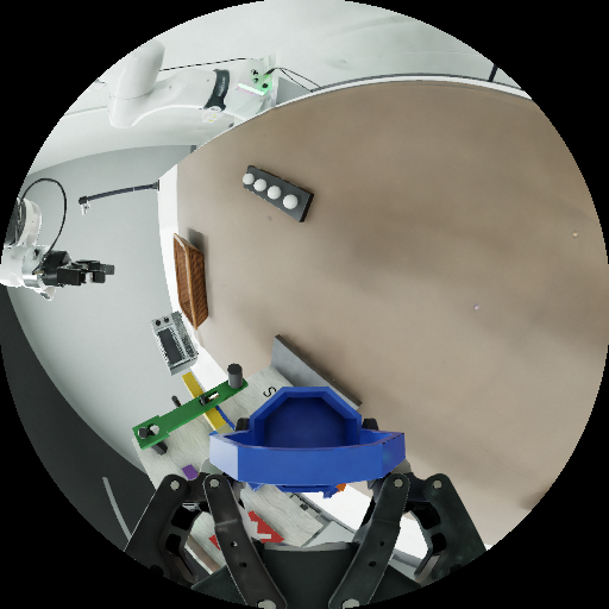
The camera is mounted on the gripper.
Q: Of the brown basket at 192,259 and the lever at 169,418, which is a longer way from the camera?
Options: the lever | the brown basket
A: the brown basket
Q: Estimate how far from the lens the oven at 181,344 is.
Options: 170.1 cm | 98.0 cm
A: 98.0 cm
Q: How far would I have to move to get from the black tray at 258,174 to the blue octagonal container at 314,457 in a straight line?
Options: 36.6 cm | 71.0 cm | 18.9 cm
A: 36.6 cm
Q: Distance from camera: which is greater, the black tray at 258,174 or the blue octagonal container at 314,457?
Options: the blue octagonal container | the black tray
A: the black tray
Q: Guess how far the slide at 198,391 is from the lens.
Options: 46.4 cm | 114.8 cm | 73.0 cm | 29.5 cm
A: 29.5 cm
